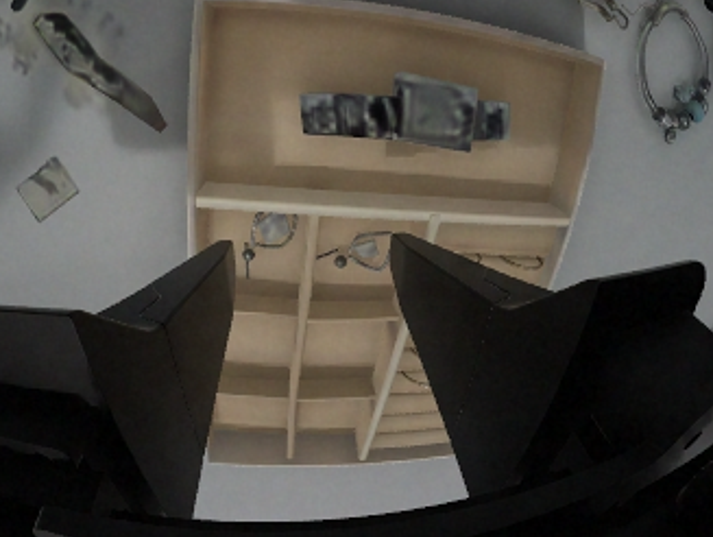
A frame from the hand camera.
Given the earring at (273, 223) and the silver wristwatch at (439, 101), the farther one from the lens is the earring.
The estimated depth of the spot at pixel (683, 348) from the camera is four centimetres.
Relative to the camera, the silver charm bangle at (694, 108) sits at a depth of sixteen centimetres.
The depth of the spot at pixel (557, 92) is fifteen centimetres.
From the viewpoint, the spot at pixel (323, 455) is farther than the spot at pixel (230, 343) by approximately three centimetres.
The actual distance between the earring at (273, 223) and the spot at pixel (683, 348) is close to fourteen centimetres.
With the spot at pixel (151, 442) set to zero depth, the spot at pixel (258, 134) sits at nine centimetres.
The spot at pixel (214, 225) sits fifteen centimetres from the camera.
